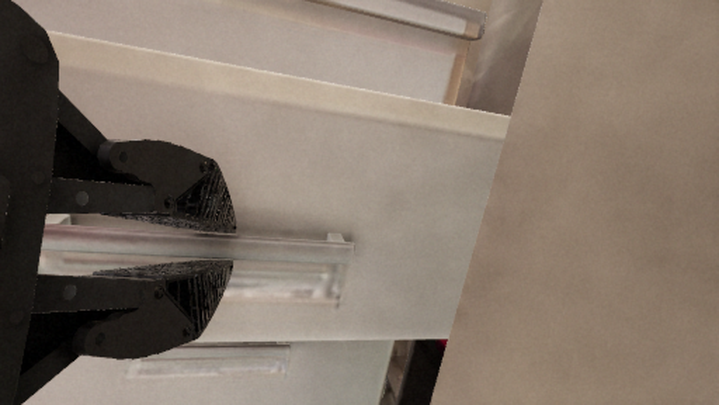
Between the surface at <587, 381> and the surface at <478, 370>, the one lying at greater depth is the surface at <478, 370>.
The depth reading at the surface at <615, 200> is 80 mm.
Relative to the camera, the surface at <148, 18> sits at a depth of 294 mm.
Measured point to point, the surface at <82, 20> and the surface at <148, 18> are 46 mm apart.
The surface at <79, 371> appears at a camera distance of 357 mm.
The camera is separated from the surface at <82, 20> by 284 mm.
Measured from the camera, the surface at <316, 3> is 319 mm away.
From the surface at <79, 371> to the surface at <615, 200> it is 454 mm.
